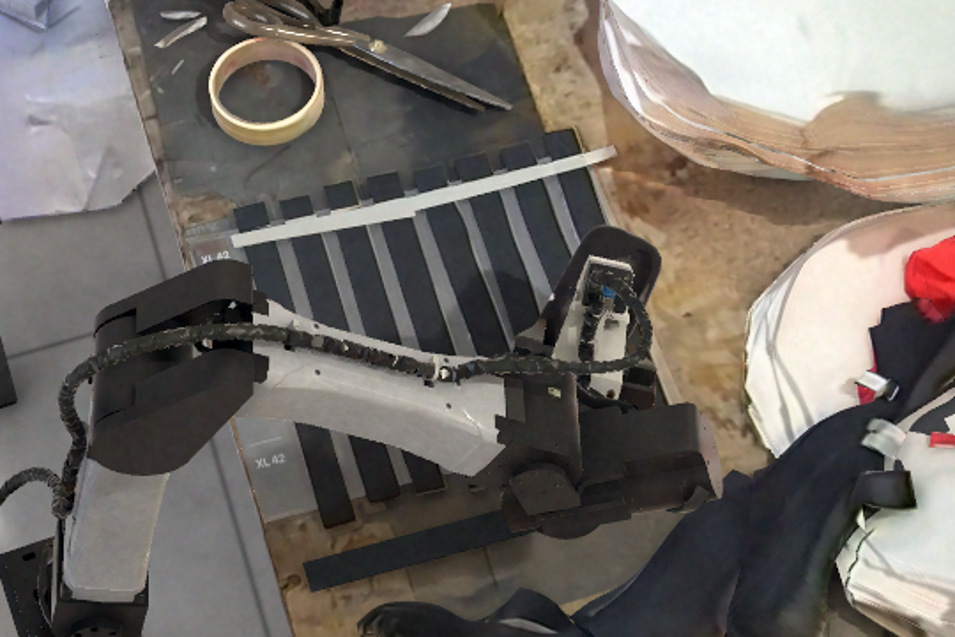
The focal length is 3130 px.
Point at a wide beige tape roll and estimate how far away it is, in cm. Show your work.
Location: (227, 62)
Opposite edges: (210, 91), (323, 91)
Apparent size = 323 - 210 = 113 px
Real size ≈ 9.0 cm
Depth = focal length · real size / apparent size = 3130 · 9.0 / 113 = 249.3 cm
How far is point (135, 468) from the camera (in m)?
1.920
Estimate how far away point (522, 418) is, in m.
1.945
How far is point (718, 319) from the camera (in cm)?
238.4
